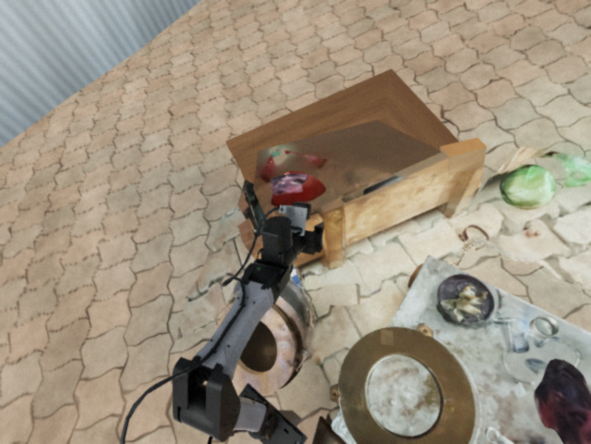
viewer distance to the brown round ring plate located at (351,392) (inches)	32
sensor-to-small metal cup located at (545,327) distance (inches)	32
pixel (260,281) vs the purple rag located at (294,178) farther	purple rag located at (294,178)
